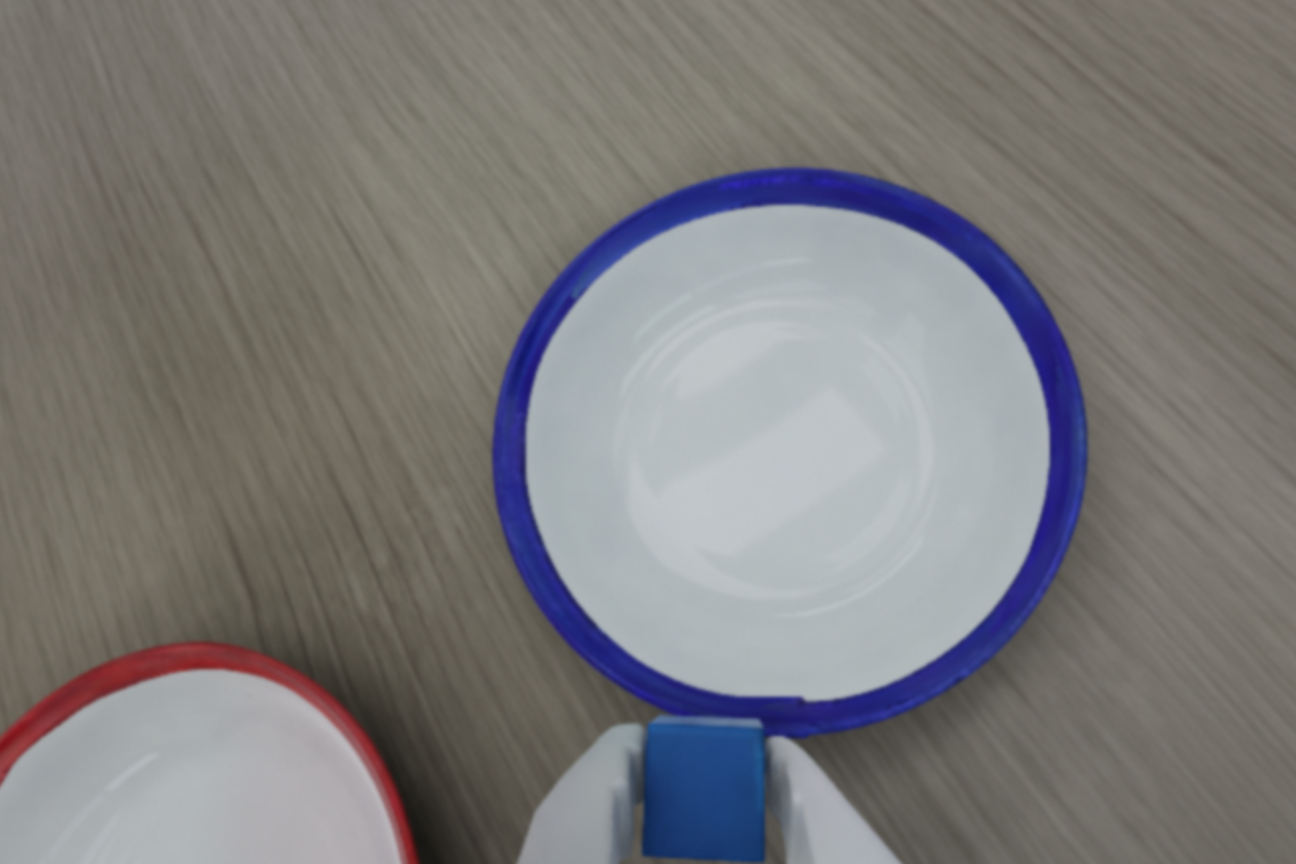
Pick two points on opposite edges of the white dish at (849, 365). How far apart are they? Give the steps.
Real span ≈ 14.1 cm
Opposite edges: (501, 385), (1079, 514)
Span in pixels = √((1079 − 501)² + (514 − 385)²) = 592 px
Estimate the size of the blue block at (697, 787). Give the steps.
Real span ≈ 1.9 cm
Opposite edges: (644, 786), (763, 790)
Span in pixels = √((763 − 644)² + (790 − 786)²) = 119 px
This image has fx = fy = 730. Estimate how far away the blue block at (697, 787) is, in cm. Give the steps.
Distance = focal length × real span ÷ span in pixels = 730 × 1.9 ÷ 119 = 11.7 cm
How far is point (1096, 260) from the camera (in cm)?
21.0
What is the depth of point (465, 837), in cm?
19.1
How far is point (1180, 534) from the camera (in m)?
0.183
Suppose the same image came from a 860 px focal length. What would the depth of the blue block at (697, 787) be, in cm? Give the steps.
Distance = focal length × real span ÷ span in pixels = 860 × 1.9 ÷ 119 = 13.7 cm
